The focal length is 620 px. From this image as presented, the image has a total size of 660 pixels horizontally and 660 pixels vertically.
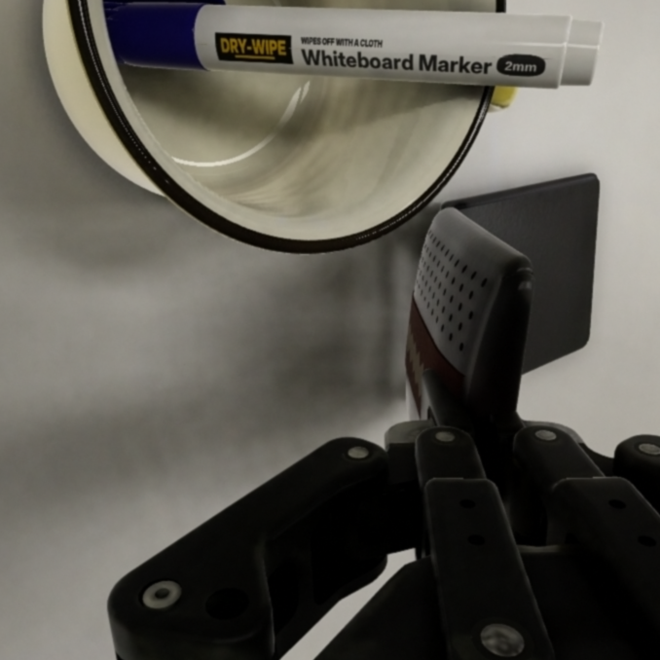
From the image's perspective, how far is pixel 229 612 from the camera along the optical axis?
0.285ft

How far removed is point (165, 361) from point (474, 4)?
147 mm

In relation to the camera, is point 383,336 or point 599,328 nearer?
point 383,336

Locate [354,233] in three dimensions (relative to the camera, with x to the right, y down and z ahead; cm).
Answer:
(0.6, -2.2, 14.2)

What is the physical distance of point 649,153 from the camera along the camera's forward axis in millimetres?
315

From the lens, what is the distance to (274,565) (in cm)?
10.0

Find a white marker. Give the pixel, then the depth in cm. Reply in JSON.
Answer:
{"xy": [550, 58], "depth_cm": 13.1}

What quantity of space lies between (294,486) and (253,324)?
12.9 centimetres

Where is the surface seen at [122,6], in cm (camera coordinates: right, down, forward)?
(-5.3, -8.3, 16.0)

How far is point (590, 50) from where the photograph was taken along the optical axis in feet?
0.422

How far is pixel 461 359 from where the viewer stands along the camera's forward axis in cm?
14.8

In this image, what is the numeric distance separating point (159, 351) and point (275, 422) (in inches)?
2.29

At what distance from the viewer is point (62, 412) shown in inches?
8.19

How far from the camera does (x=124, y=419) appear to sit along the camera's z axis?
0.219 meters

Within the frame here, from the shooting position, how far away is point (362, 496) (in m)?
0.117

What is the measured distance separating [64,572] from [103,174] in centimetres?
14.2

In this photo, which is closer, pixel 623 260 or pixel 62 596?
pixel 62 596

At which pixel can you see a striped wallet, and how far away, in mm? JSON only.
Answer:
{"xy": [541, 250], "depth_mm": 278}

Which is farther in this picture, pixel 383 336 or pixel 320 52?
pixel 383 336
